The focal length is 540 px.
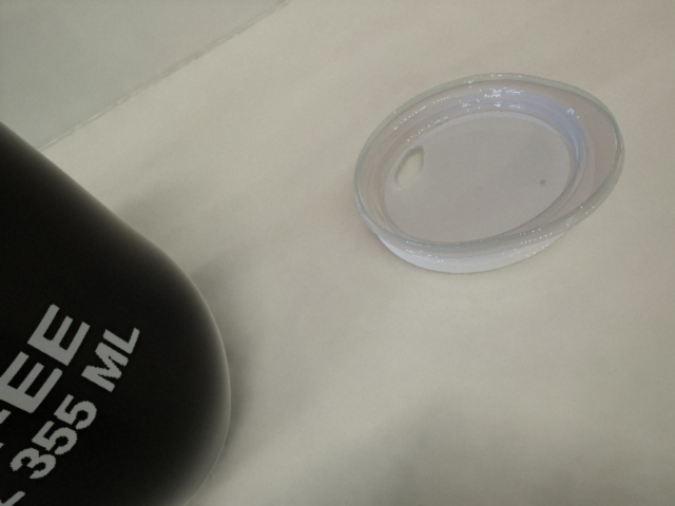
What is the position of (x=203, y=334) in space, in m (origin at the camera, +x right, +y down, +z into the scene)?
(-0.034, 0.021, 0.137)

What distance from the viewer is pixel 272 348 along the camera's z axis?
179 millimetres

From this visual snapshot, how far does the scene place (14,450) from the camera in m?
0.097

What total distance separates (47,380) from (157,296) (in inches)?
1.25

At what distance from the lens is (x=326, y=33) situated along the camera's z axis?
11.36 inches

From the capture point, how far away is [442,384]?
0.493 feet

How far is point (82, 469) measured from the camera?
10.7 centimetres

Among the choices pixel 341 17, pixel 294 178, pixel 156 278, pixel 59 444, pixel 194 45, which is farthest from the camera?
pixel 194 45

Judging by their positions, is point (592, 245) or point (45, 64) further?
point (45, 64)

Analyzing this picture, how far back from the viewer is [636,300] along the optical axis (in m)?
0.144

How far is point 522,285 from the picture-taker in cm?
15.9

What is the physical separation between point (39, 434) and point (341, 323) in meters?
0.095

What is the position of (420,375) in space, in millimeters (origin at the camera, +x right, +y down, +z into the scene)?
(24, 35, 154)

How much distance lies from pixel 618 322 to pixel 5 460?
14.2cm

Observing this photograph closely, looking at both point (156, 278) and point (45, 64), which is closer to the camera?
point (156, 278)

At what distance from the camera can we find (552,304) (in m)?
0.152

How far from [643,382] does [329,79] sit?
19.1 cm

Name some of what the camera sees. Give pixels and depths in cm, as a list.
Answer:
- clear tumbler lid [471, 179]: 18.2 cm
